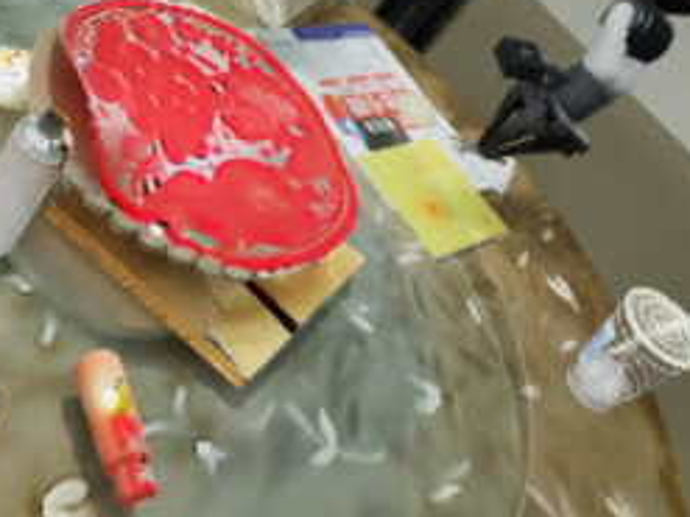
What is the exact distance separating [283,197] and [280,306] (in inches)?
4.08

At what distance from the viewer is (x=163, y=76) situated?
3.870ft

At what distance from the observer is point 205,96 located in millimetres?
1199

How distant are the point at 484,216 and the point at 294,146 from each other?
1.336ft

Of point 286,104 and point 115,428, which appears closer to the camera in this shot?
point 115,428

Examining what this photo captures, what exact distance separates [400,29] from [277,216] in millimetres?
976

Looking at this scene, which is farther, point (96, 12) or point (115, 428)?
point (96, 12)

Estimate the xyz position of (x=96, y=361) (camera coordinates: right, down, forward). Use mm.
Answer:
(-194, 81, 1000)

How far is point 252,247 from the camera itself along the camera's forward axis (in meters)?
1.103

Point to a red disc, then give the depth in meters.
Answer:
[196, 90], 1.196 meters

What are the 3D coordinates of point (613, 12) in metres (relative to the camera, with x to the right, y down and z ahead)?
(0.266, -0.248, 1.352)

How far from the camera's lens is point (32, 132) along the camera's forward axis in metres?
0.974

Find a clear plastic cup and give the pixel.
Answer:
[599,387]

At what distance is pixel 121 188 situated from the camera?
1058 mm

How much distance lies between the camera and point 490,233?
1.556m

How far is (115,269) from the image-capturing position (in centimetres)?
112.5

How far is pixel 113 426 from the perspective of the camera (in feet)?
3.187

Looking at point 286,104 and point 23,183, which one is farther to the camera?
point 286,104

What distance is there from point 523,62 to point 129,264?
1.498 ft
